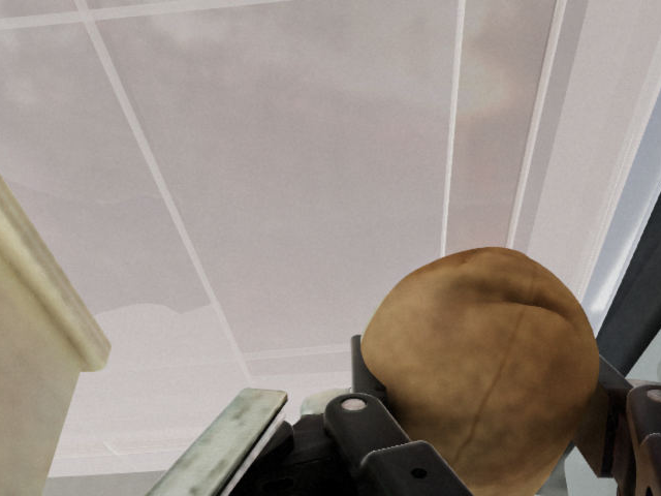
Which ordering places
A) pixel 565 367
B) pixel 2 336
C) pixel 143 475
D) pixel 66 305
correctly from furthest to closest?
pixel 143 475 > pixel 66 305 > pixel 2 336 > pixel 565 367

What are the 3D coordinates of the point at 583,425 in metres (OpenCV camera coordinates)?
(0.060, 0.042, 0.137)

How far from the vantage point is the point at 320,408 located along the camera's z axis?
0.414 ft

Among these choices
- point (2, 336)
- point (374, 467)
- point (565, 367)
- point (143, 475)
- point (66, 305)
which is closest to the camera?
point (374, 467)

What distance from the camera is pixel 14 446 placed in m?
0.176

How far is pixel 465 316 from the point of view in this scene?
0.382 feet

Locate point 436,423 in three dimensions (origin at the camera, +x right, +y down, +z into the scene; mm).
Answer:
(21, 35, 118)

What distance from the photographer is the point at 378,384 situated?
0.131 meters

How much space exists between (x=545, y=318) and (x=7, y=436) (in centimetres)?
15.2

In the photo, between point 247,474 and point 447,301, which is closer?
point 247,474

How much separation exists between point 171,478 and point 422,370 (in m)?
0.052

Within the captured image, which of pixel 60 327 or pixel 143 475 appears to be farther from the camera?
pixel 143 475

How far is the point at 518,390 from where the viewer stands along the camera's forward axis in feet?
0.361

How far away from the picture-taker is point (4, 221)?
0.162 m

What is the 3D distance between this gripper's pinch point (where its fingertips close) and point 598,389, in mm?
43

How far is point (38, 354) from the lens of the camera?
19.0cm

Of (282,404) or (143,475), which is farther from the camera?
(143,475)

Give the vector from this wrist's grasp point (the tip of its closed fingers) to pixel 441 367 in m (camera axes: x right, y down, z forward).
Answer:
(-0.015, -0.008, -0.050)

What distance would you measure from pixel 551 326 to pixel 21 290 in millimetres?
152

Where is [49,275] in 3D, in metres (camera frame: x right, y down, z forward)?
(-0.085, 0.008, 0.182)

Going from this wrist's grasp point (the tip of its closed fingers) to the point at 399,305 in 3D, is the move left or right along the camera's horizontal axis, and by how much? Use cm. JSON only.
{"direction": "left", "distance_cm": 2.1}

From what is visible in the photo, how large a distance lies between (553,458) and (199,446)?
8.7 centimetres

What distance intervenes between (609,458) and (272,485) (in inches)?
2.90

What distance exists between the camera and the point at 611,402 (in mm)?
123

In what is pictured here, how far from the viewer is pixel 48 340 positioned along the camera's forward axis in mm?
195

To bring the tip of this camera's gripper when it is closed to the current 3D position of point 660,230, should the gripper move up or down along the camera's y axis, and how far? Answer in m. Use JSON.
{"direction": "up", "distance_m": 0.039}

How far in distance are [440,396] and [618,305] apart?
215 mm
